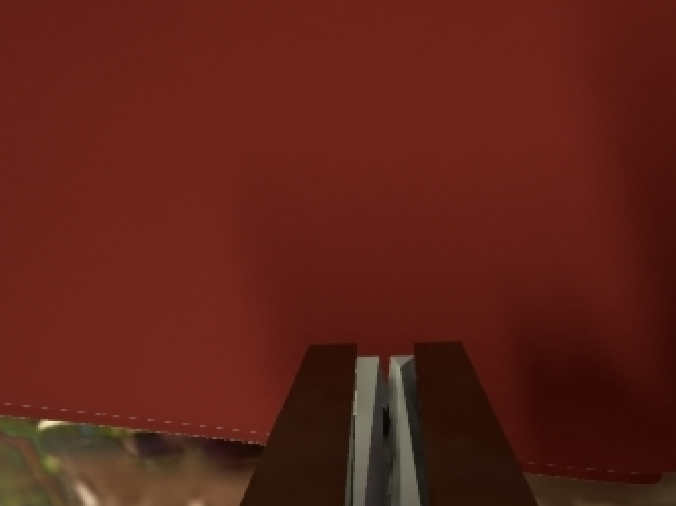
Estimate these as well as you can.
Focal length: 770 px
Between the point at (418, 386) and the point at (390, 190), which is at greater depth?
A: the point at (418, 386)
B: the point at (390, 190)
B
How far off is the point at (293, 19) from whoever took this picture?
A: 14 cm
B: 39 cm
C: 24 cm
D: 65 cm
A
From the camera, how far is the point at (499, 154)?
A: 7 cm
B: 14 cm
B
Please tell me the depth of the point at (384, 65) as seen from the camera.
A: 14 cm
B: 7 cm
A
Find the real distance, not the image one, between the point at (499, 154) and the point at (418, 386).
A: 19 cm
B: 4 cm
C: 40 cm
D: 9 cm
D
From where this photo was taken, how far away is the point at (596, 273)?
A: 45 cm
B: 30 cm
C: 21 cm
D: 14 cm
D
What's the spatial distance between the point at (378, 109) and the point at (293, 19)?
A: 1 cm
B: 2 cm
B
